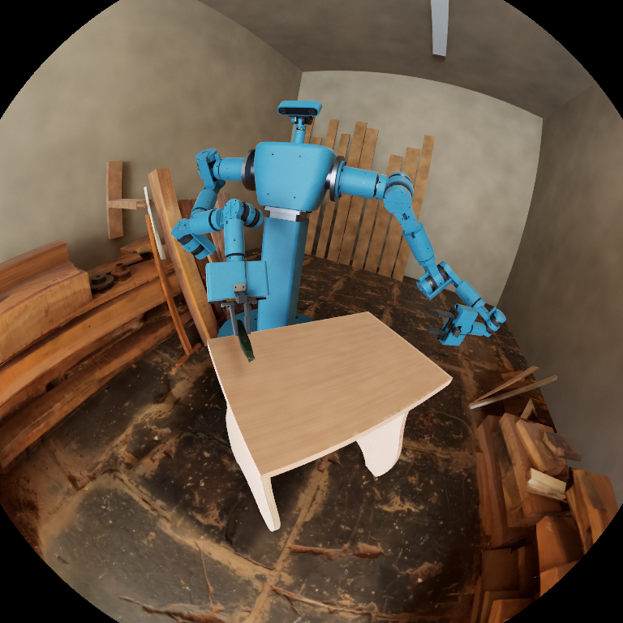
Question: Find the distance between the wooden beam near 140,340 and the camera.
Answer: 45.3 in

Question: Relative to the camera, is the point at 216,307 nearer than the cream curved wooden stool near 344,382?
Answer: no

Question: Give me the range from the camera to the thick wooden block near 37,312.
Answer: 21.7 in

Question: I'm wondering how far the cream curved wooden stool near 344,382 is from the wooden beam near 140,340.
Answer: 45.8 in

